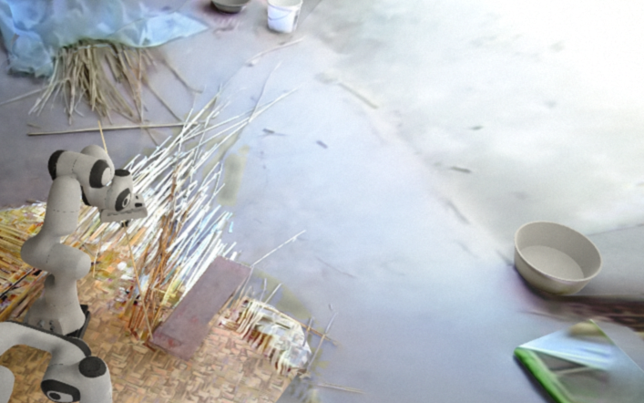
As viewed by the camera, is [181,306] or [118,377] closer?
[118,377]

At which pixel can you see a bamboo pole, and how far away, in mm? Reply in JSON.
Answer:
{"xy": [135, 127], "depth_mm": 3841}

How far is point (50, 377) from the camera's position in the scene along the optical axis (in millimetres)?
1859

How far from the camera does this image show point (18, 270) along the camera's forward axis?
293.8 cm

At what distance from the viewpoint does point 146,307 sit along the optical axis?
2836mm

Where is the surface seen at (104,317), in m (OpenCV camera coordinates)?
(-0.869, 0.463, 2.794)

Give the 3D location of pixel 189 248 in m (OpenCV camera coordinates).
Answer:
(-0.596, 0.209, 3.135)

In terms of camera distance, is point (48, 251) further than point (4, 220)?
No

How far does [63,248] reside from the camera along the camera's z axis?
245.0 cm

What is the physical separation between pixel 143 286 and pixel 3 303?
1.794 feet

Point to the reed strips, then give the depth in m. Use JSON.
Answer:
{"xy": [12, 307], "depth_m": 2.755}

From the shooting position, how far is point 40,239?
2.42 m

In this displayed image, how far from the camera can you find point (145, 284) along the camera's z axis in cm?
294.8

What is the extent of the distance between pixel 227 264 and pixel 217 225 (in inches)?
11.31

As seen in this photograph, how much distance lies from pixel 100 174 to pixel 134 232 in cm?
79.2

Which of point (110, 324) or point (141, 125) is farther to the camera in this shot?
point (141, 125)

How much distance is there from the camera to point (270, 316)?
2.91 meters

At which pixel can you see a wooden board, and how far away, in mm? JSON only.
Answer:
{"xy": [208, 301], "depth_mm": 2902}

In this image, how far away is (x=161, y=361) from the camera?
8.750ft

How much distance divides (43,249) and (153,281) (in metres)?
0.59
